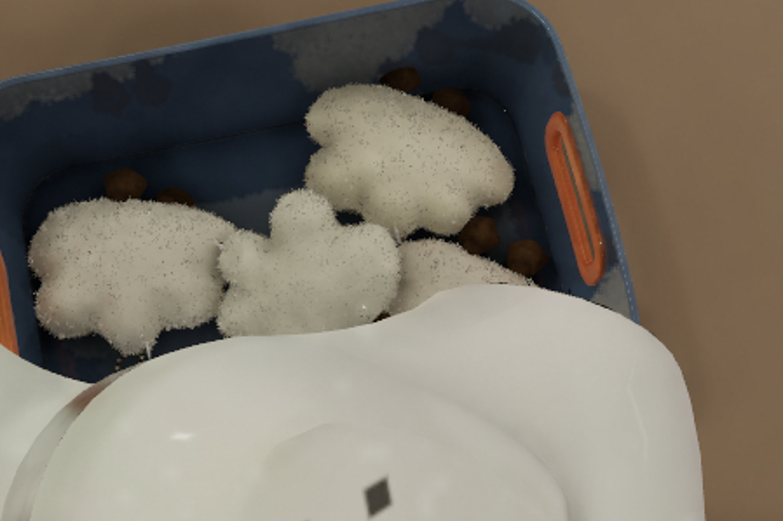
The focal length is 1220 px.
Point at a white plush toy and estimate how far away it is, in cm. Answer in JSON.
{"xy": [102, 250], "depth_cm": 56.9}
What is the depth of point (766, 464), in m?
0.607
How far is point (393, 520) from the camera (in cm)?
23.9
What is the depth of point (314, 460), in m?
0.234
